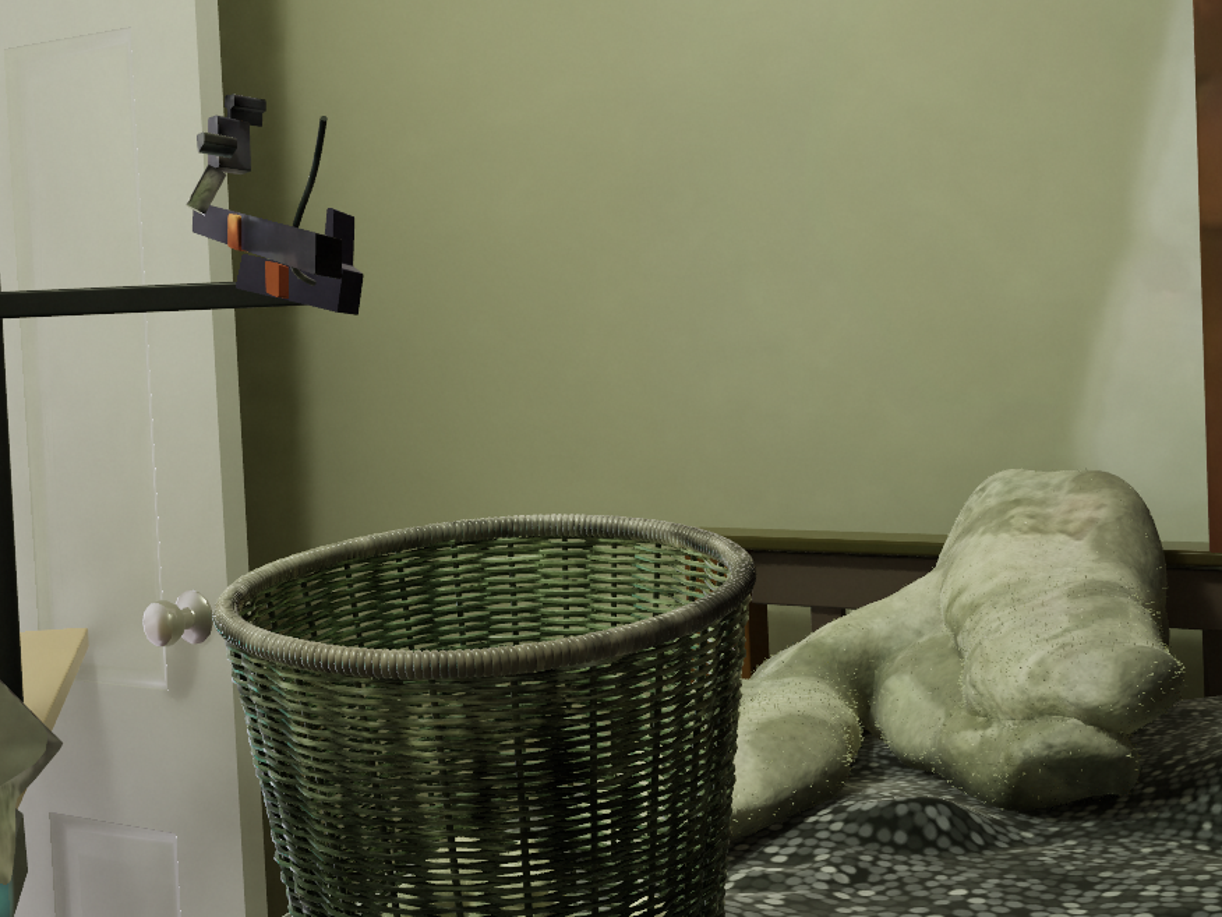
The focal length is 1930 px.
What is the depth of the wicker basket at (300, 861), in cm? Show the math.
Actual span ≈ 23.2 cm
Opposite edges: (245, 715), (740, 715)
Span in pixels = 740 − 245 = 495 px
Depth = focal length × actual span / span in pixels = 1930 × 23.2 / 495 = 90.5 cm
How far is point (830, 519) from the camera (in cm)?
209.9
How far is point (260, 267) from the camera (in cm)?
162.6
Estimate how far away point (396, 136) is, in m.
2.415
